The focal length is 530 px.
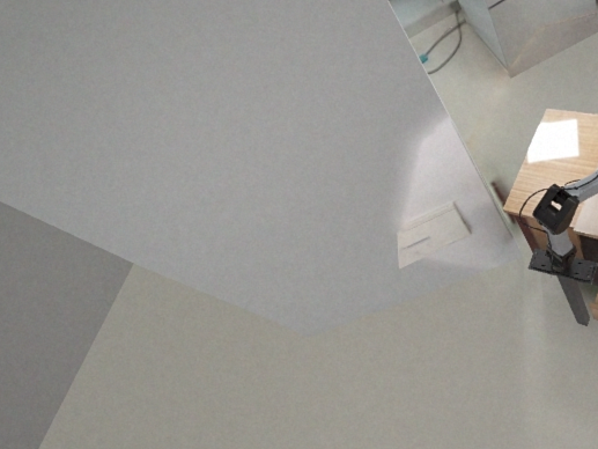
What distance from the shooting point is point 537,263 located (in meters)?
1.951

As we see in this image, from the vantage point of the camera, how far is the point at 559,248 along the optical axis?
1745 millimetres

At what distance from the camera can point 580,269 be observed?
1.870 metres

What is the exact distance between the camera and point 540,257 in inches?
76.89
